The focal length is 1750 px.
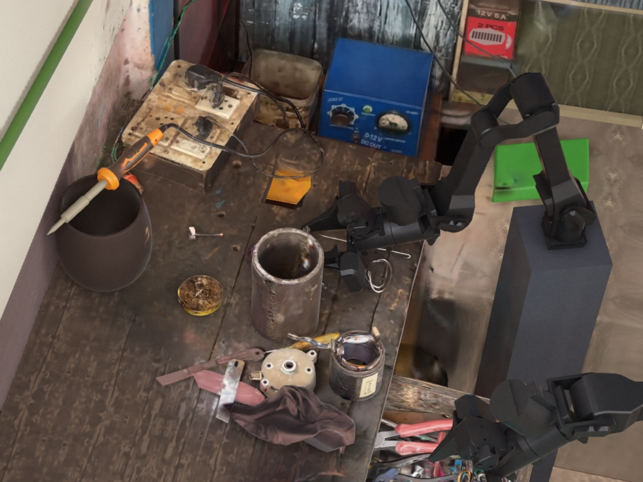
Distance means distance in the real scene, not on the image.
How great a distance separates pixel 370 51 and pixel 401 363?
0.614 metres

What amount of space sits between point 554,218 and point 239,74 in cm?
58.6

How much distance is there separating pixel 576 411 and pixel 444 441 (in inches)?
8.26

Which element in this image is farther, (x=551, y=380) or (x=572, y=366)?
(x=572, y=366)

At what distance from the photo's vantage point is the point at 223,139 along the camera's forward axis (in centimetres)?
297.7

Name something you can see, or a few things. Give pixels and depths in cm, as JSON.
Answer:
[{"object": "reddish-brown flat metal bar", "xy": [166, 381], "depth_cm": 272.9}, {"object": "grey motor housing cylinder", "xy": [356, 383], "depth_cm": 268.6}, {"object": "soldering iron", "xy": [132, 158], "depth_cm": 277.9}, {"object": "dark hollow cylinder", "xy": [287, 287], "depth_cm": 267.5}, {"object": "brown cloth rag", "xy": [295, 424], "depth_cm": 260.4}, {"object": "silvery metal bracket", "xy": [233, 377], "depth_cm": 273.2}]

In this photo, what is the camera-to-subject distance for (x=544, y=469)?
3.440m

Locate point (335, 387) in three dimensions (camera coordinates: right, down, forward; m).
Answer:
(0.022, 0.228, 2.721)

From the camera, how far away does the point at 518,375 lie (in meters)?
3.157

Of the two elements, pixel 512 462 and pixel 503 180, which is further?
pixel 503 180

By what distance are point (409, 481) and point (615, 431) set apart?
562 millimetres

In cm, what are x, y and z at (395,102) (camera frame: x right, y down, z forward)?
(13.9, -26.0, 329.3)

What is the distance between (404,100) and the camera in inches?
129.82

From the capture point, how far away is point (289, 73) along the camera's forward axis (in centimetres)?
345.8

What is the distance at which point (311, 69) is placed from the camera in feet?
11.254

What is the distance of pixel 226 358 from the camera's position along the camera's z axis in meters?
2.761

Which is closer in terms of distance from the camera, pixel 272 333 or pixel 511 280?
pixel 272 333

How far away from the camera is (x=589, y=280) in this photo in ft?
9.700
